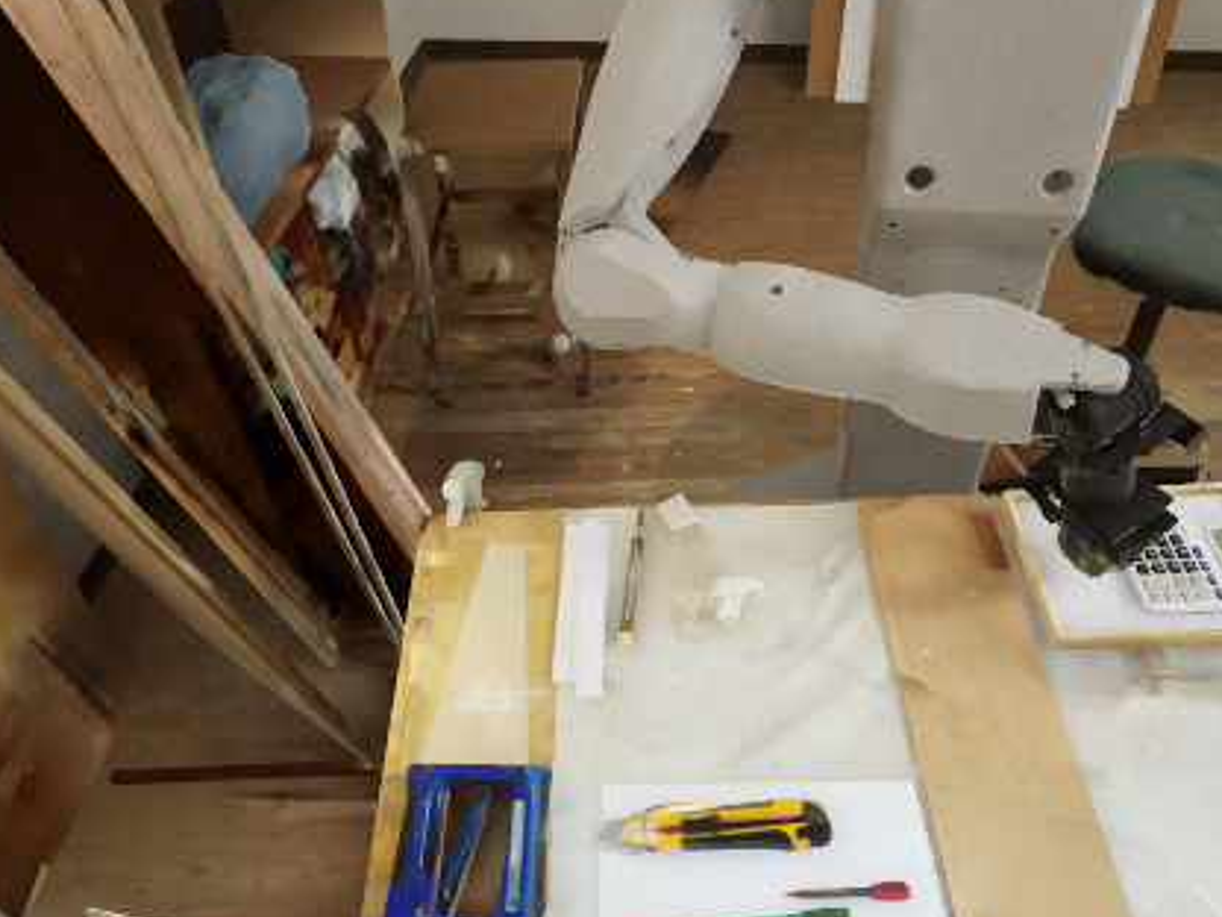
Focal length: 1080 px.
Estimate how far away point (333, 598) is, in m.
2.117
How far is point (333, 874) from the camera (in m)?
1.833
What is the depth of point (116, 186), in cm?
148.3
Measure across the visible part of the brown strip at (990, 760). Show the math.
Actual size ≈ 14.2 cm
Opposite edges: (922, 784), (1069, 733)
Size in the image = √((1069 − 922)² + (784 − 733)²) = 156 px
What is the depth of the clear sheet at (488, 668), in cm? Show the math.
Actual size ≈ 10.7 cm
Opposite edges: (420, 659), (528, 674)
Size in the image = √((528 − 420)² + (674 − 659)²) = 109 px
Depth = focal length × actual size ÷ size in the image = 1080 × 10.7 ÷ 109 = 106.0 cm
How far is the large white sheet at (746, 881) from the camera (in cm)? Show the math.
Actual size ≈ 27.0 cm
Opposite edges: (599, 881), (939, 881)
Size in the image = 939 − 599 = 340 px
Depth = focal length × actual size ÷ size in the image = 1080 × 27.0 ÷ 340 = 85.8 cm
